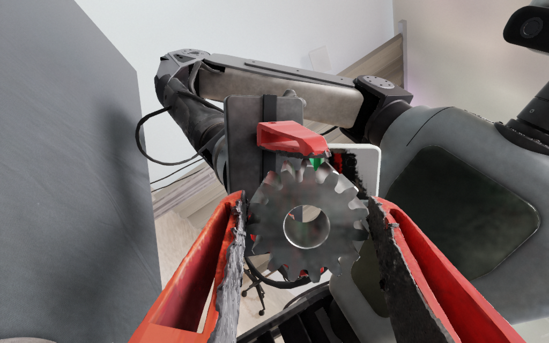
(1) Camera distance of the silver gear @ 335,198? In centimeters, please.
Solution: 8.7
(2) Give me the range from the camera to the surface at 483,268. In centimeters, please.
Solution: 29.9
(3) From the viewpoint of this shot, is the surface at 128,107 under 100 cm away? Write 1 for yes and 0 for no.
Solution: 1
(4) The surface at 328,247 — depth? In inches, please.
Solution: 3.5
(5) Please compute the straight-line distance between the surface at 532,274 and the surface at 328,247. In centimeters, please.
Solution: 31.6
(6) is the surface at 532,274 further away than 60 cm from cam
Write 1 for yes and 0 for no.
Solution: 0
